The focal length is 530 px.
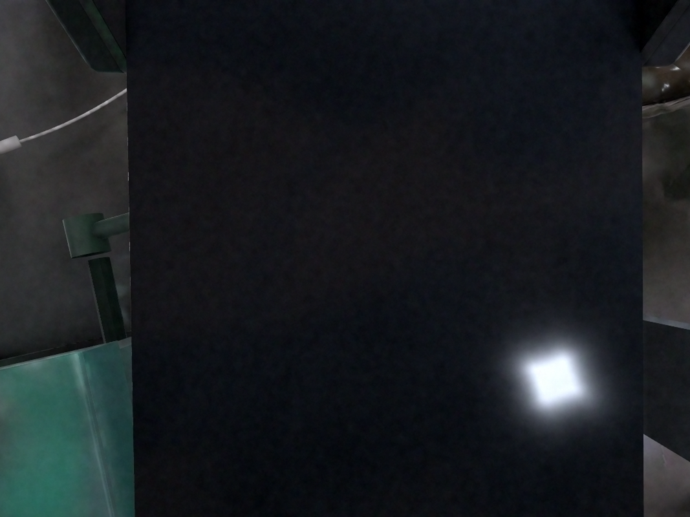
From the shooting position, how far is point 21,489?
27.2cm

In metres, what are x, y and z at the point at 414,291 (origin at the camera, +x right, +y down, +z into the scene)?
(0.010, 0.005, 0.075)

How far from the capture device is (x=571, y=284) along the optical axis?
2.96 inches

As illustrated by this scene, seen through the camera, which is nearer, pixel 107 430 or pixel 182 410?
pixel 182 410

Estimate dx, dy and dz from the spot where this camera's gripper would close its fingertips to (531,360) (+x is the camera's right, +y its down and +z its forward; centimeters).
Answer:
(2.1, -0.6, 0.7)

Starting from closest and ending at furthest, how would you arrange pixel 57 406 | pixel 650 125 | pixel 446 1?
1. pixel 446 1
2. pixel 57 406
3. pixel 650 125

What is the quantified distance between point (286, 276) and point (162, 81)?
0.106 feet

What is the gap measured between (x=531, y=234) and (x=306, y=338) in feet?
0.115

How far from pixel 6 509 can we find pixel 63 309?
0.838m

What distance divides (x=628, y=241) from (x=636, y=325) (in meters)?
0.012

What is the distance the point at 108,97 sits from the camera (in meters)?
1.023

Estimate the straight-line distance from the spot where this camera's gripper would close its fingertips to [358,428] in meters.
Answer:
0.008

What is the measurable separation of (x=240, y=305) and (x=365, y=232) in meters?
0.020

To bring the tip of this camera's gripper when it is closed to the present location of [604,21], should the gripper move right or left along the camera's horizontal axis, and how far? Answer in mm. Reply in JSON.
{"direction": "right", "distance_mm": 31}

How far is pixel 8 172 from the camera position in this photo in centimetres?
102.6

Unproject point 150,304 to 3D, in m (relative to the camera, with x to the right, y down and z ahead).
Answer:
(-0.027, 0.007, 0.076)

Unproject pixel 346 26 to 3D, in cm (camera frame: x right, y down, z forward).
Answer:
(0.0, -3.3, 7.5)

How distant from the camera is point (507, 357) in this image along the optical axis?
0.075m

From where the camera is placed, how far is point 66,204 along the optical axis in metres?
1.025

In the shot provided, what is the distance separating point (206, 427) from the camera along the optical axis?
76mm

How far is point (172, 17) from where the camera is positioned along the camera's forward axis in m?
0.075

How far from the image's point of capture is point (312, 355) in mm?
76

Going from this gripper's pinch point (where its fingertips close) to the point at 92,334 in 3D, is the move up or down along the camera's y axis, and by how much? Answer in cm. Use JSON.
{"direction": "down", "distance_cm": 12.4}

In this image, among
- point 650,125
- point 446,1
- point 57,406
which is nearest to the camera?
point 446,1

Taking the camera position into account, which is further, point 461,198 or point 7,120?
point 7,120

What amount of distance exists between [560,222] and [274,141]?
0.042m

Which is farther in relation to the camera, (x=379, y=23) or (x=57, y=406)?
(x=57, y=406)
